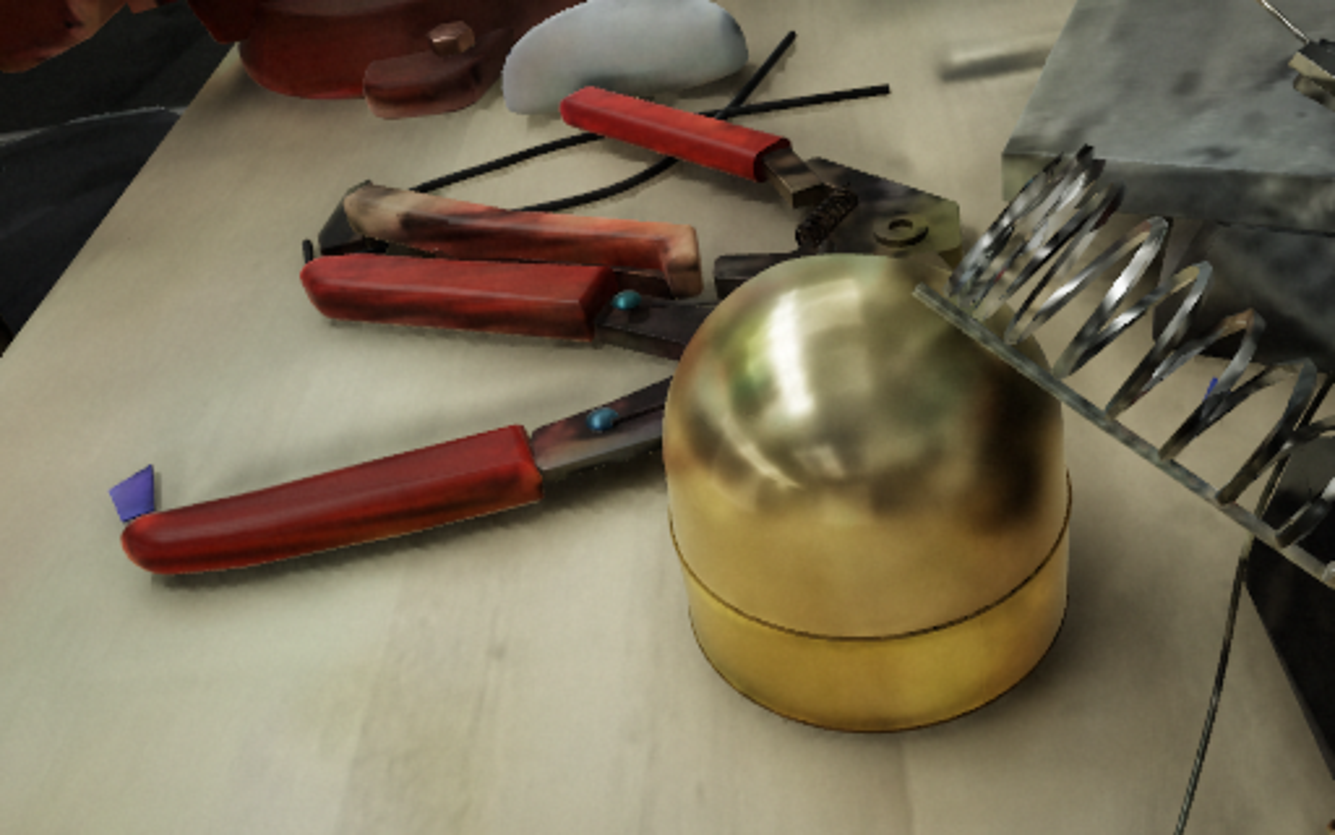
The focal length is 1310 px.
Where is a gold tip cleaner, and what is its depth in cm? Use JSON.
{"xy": [900, 601], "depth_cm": 19.2}
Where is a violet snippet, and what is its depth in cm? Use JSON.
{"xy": [139, 502], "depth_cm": 28.8}
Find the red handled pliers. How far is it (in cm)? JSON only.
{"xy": [475, 489], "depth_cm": 26.0}
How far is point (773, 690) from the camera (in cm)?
21.2
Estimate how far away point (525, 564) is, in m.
0.26
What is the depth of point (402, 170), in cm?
40.4
